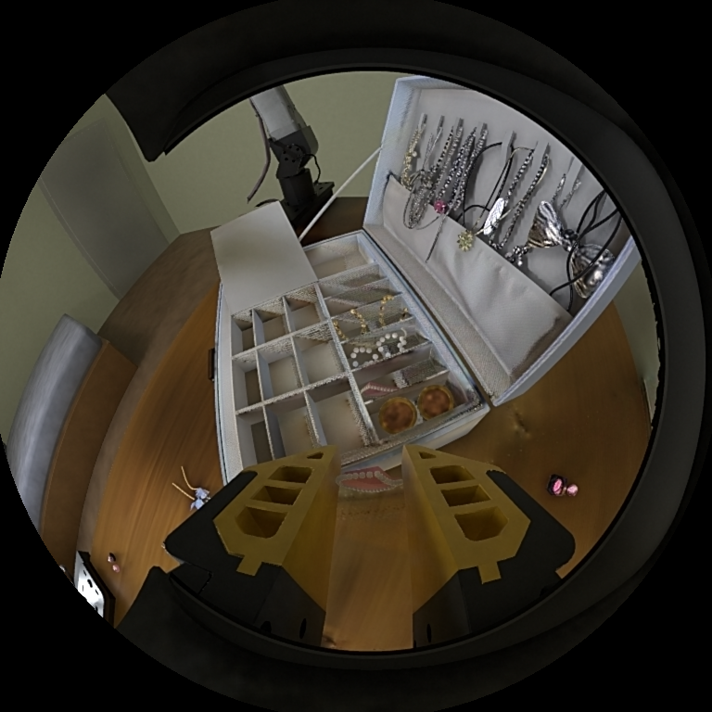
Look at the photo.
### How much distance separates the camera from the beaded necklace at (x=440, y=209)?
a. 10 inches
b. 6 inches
b

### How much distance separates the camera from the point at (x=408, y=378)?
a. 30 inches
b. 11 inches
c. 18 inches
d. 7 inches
d

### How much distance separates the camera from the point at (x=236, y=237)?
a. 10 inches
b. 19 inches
a

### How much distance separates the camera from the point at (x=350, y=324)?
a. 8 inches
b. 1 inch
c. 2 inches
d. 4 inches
a

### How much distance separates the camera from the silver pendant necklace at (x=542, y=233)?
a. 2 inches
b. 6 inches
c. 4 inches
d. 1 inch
c

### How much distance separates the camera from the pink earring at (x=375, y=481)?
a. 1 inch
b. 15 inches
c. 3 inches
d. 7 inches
c

